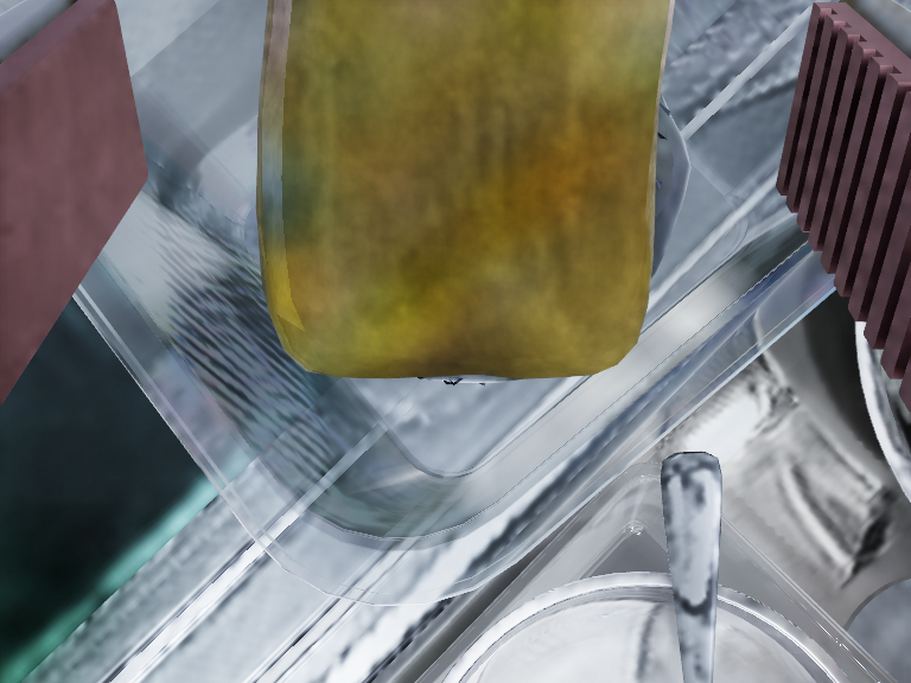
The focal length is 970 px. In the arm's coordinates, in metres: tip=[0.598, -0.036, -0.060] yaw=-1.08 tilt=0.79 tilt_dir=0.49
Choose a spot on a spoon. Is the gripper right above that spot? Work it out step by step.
Spoon: pixel (696, 483)
Going straight down, the gripper lands at: (461, 170)
Offset right in the picture ≈ 0.071 m
Offset up in the picture ≈ -0.035 m
Picture right, in the arm's axes = (cos(yaw), sin(yaw)) = (cos(-1.08), sin(-1.08)) = (0.471, -0.882)
Picture up, in the arm's axes = (-sin(yaw), cos(yaw)) = (0.882, 0.471)
Move = offset right * picture right + offset up * picture up = 0.071 * (0.471, -0.882) + (-0.035) * (0.882, 0.471) = (0.003, -0.079) m
Target = tip + move = (0.598, -0.036) + (0.003, -0.079) = (0.601, -0.115) m
Length of the move = sqrt(0.003^2 + (-0.079)^2) = 0.079 m
Lined up (within 0.02 m)? 0.079 >= 0.02, so no
